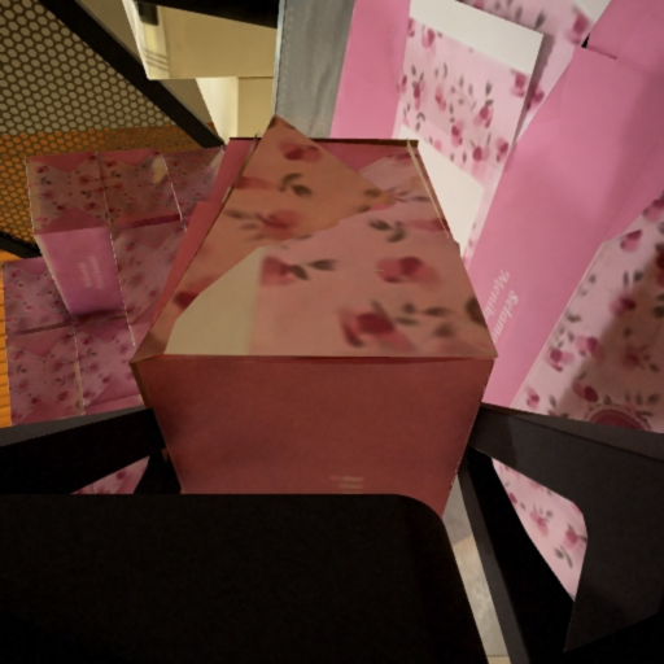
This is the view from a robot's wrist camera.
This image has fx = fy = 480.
Operator: Say the depth of the pink floral box at [375, 326]. Give it in m.
Robot: 0.098 m
Operator: I want to know how far the spot at pixel [506, 592] is from the camera. Give it in m.
Robot: 0.091 m
Operator: what depth is the spot at pixel [405, 64] at
Give it in m.
Robot: 0.307 m
Operator: Camera distance of the spot at pixel [145, 424], in m?
Robot: 0.097 m
Operator: The spot at pixel [33, 7] — depth, in m?
Robot: 0.981 m
Operator: what depth is the spot at pixel [68, 272] at
Give it in m.
Robot: 0.525 m
